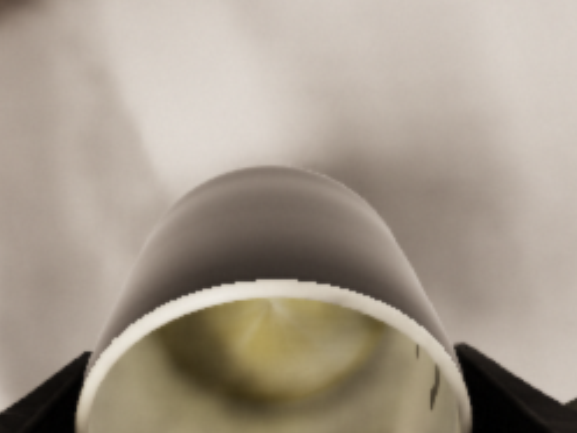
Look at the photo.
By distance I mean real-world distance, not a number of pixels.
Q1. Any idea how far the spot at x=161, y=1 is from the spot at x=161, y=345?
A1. 12.2 centimeters

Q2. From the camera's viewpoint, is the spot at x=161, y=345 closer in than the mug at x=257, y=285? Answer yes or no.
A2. No

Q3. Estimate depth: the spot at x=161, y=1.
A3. 15.0 centimeters

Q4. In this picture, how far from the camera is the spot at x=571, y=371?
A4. 19.4 centimeters

